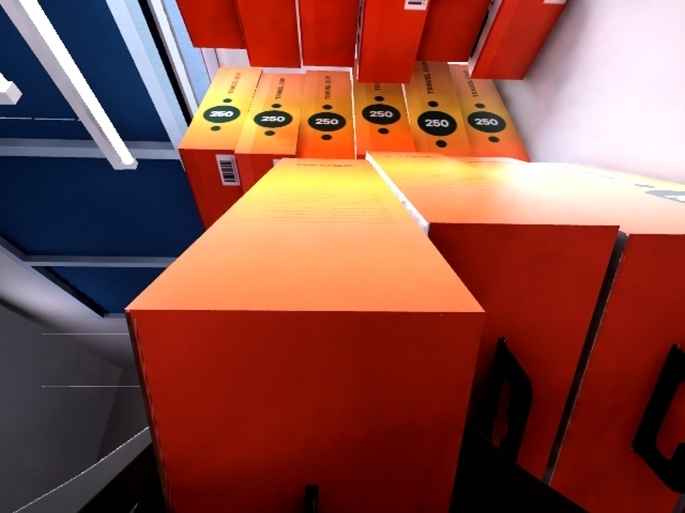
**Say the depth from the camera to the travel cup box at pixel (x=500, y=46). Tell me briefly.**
33.9 cm from the camera.

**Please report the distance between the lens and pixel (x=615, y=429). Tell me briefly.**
Somewhere near 12.9 cm.

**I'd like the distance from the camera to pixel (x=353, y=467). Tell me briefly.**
About 6.7 cm.

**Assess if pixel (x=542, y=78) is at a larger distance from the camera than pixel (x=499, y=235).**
Yes.

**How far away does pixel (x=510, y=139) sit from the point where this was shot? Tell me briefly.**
Its depth is about 37.5 cm.

